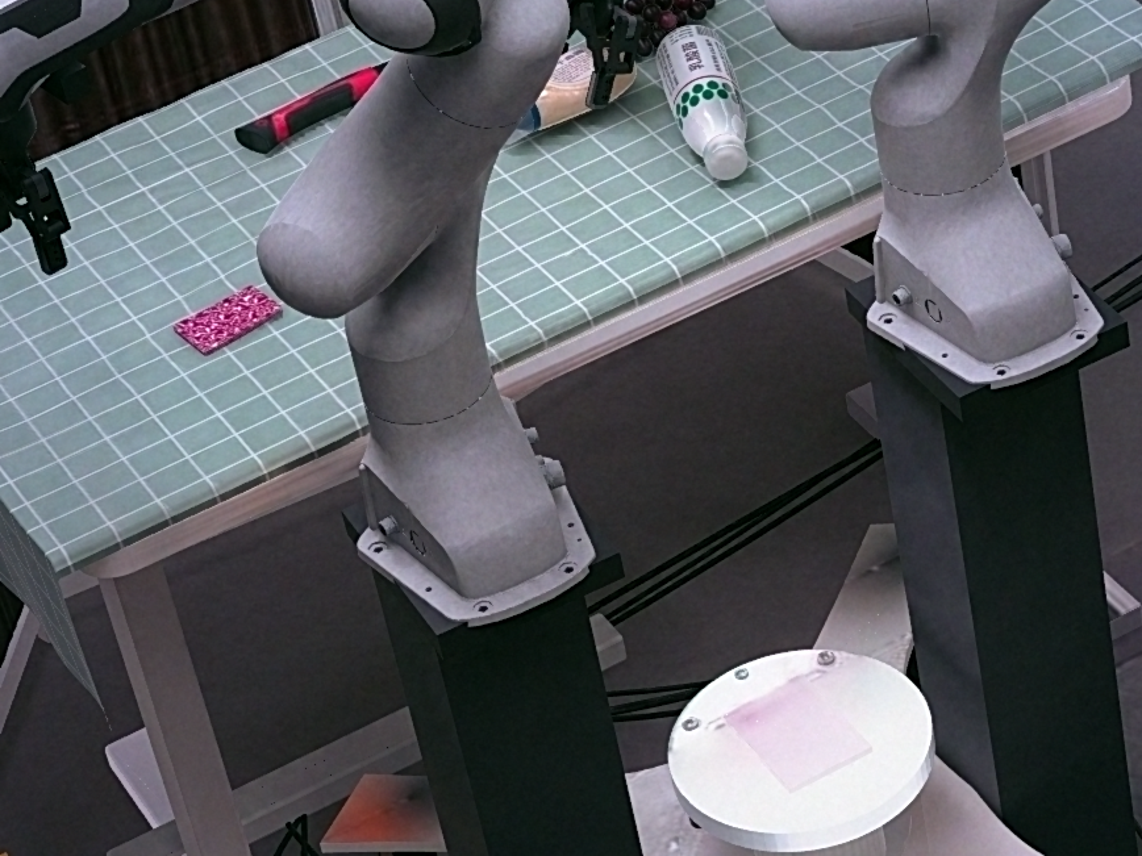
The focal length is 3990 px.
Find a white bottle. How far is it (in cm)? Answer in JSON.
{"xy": [697, 71], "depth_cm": 381.8}
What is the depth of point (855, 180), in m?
3.75
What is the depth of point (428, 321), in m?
3.25
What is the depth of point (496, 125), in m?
3.05
